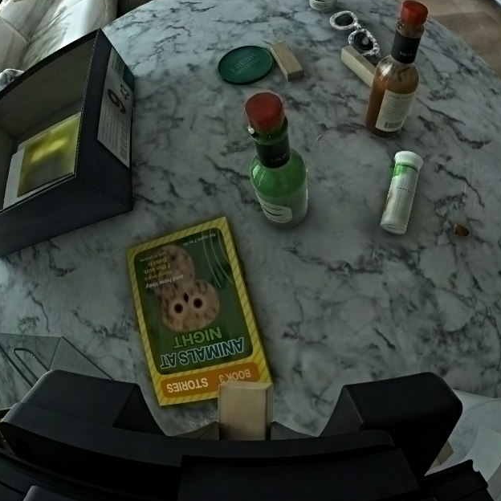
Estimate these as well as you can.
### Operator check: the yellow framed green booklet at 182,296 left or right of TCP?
left

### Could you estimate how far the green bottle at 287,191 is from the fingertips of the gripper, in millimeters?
around 174mm

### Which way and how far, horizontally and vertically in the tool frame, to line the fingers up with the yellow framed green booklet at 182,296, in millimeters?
left: 68mm, then down: 14mm

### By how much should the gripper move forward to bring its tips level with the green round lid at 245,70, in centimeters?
around 33.8cm

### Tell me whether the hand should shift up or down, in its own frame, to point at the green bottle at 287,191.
up

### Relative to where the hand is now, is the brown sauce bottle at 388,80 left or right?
right

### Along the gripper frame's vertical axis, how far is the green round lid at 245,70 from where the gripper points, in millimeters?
up: 264mm

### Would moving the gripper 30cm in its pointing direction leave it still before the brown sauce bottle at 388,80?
no

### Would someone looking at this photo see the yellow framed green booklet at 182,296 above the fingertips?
yes

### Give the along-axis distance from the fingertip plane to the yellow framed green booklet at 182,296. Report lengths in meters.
around 0.188m

